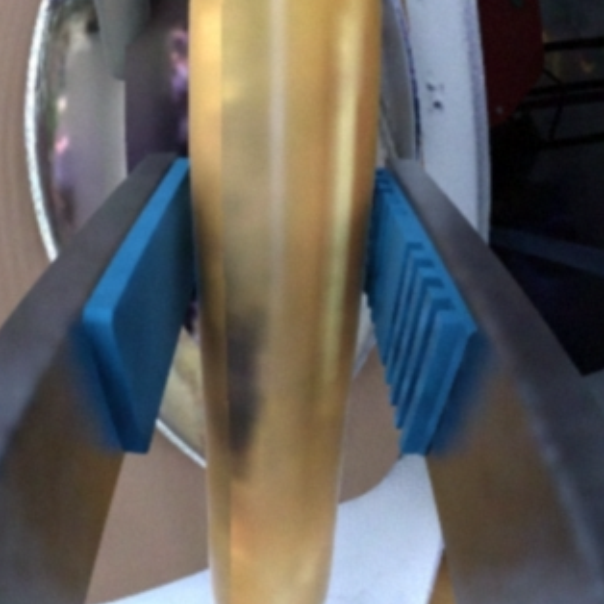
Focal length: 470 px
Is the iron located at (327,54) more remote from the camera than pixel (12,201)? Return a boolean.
False
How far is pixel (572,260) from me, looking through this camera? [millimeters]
647
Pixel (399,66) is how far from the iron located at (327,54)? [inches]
4.1
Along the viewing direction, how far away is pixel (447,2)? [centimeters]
16.8
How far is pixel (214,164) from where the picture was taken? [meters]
0.061
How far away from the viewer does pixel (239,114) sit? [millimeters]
57
